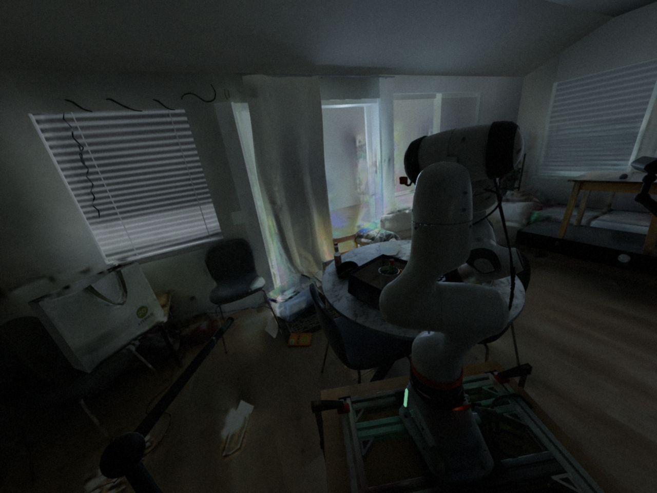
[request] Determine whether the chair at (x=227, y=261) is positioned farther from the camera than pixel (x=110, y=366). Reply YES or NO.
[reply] YES
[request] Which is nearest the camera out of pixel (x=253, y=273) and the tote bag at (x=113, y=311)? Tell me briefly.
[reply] Going with the tote bag at (x=113, y=311).
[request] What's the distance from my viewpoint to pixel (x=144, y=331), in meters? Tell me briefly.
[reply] Estimated at 1.55 meters.
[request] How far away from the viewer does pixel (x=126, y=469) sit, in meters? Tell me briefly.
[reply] Looks like 0.35 meters.
